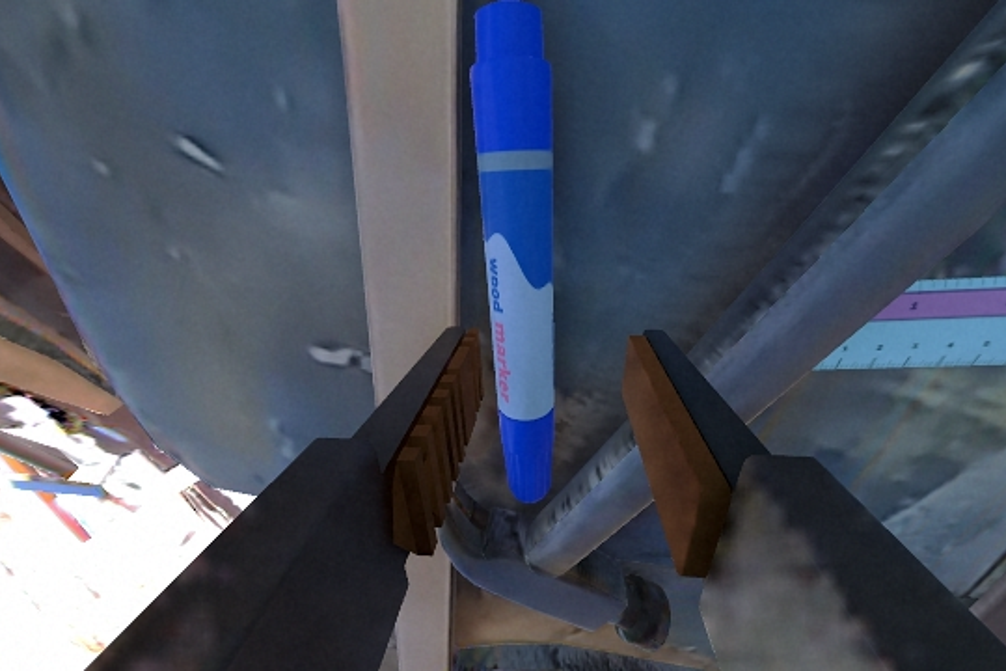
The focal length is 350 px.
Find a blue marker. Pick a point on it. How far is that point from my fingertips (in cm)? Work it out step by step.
Where the fingertips would meet: at (553, 363), depth ≈ 7.4 cm
Blue marker: at (511, 142), depth ≈ 7.9 cm
Forward = object depth - fingertip depth = 7.9 - 7.4 = 0.5 cm
Right of the fingertips ≈ -0.9 cm
Down from the fingertips ≈ -4.9 cm
Distance = √(forward² + right² + down²) = √(0.5² + (-0.9)² + (-4.9)²) = 5.0 cm
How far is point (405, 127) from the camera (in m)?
0.09
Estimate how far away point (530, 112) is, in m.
0.08
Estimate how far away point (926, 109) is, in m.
0.07
